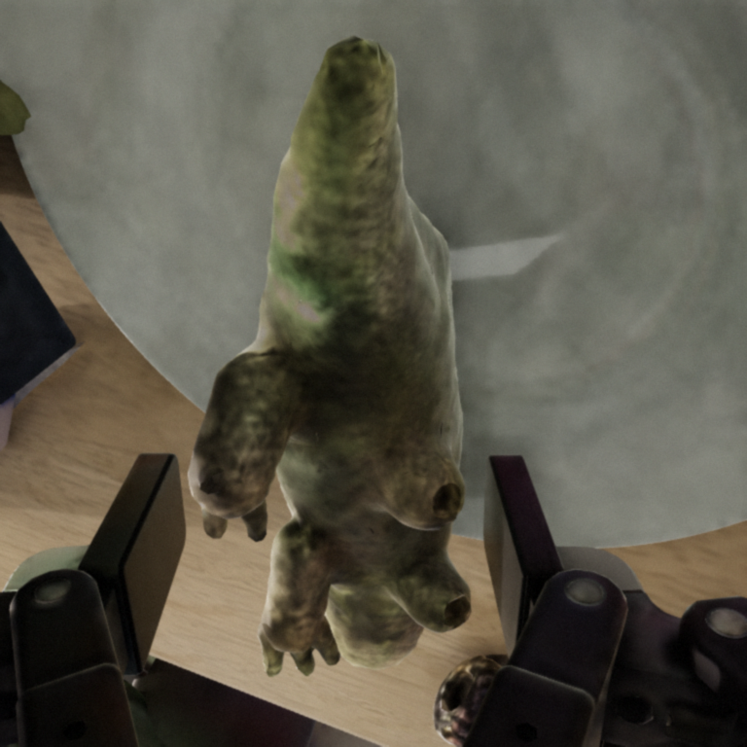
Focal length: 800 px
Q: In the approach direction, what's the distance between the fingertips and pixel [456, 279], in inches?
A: 0.6in
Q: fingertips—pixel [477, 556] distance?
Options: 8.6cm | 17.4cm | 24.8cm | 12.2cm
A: 8.6cm
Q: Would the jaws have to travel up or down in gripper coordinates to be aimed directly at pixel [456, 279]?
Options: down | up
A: up
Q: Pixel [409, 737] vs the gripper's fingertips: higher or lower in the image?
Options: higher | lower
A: lower
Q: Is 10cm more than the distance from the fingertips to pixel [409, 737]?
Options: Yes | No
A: No
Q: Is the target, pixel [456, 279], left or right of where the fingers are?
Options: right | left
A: right
